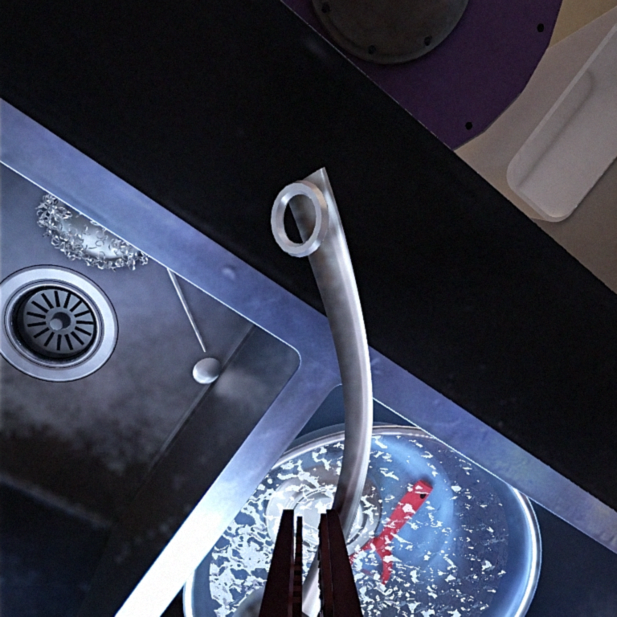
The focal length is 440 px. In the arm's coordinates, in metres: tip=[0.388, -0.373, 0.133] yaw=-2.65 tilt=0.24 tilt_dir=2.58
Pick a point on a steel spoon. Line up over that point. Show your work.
Steel spoon: at (206, 366)
Where the gripper would land: (288, 405)
Gap right in the picture: about -0.067 m
Gap up in the picture: about -0.049 m, after correcting for the viewing angle (in raw pixels, the point is above the landing spot)
Picture right, in the arm's axes = (cos(yaw), sin(yaw)) = (cos(-2.65), sin(-2.65)) = (-0.882, -0.472)
Picture up, in the arm's axes = (-sin(yaw), cos(yaw)) = (0.472, -0.882)
Move = gap right * picture right + gap up * picture up = -0.067 * (-0.882, -0.472) + (-0.049) * (0.472, -0.882) = (0.036, 0.075) m
Target = tip + move = (0.388, -0.373) + (0.036, 0.075) = (0.424, -0.298) m
Distance to move = sqrt(0.036^2 + 0.075^2) = 0.083 m
Lined up before moving (within 0.02 m)? 0.083 >= 0.02, so no
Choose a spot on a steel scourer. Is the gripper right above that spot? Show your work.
Steel scourer: at (71, 220)
Where the gripper would land: (288, 405)
Gap right in the picture: about -0.167 m
Gap up in the picture: about 0.093 m
Picture right, in the arm's axes = (cos(yaw), sin(yaw)) = (cos(-2.65), sin(-2.65)) = (-0.882, -0.472)
Picture up, in the arm's axes = (-sin(yaw), cos(yaw)) = (0.472, -0.882)
Move = gap right * picture right + gap up * picture up = -0.167 * (-0.882, -0.472) + 0.093 * (0.472, -0.882) = (0.191, -0.003) m
Target = tip + move = (0.388, -0.373) + (0.191, -0.003) = (0.579, -0.376) m
Distance to move = sqrt(0.191^2 + (-0.003)^2) = 0.191 m
Lined up (within 0.02 m)? 0.191 >= 0.02, so no
